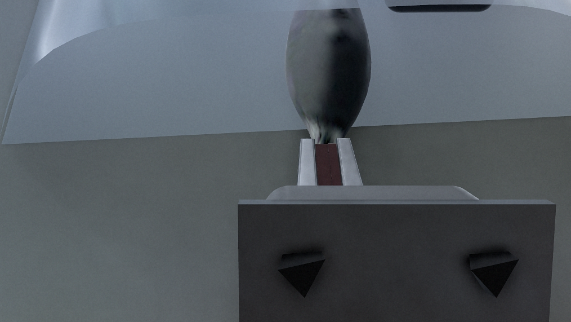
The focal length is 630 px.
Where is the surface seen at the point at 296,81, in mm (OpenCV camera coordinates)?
(3, -22, 172)

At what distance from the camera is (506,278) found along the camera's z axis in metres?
0.052

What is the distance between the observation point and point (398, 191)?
0.221 feet

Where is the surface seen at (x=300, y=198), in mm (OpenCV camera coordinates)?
(1, 4, 63)

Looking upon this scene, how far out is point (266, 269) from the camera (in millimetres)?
54

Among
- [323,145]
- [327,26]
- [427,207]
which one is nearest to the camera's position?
[427,207]

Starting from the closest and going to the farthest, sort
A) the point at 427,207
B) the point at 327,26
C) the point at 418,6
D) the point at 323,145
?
the point at 427,207 → the point at 323,145 → the point at 327,26 → the point at 418,6

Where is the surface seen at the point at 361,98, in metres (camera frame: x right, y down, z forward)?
(0.021, -0.017, 0.172)

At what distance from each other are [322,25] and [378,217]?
0.130 meters

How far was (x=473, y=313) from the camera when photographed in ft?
0.180

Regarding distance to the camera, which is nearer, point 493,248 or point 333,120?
point 493,248

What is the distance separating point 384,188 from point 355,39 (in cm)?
11.4

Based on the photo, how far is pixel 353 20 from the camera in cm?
18.2

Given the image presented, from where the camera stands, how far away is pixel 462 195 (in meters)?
0.065

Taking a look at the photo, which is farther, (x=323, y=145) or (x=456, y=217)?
(x=323, y=145)

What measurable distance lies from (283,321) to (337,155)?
0.302ft

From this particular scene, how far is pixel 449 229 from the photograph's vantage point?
0.054m

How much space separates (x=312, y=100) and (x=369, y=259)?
0.115 m

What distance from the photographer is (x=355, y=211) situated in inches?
2.11

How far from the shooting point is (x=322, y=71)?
0.551ft

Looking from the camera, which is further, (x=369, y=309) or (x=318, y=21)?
(x=318, y=21)
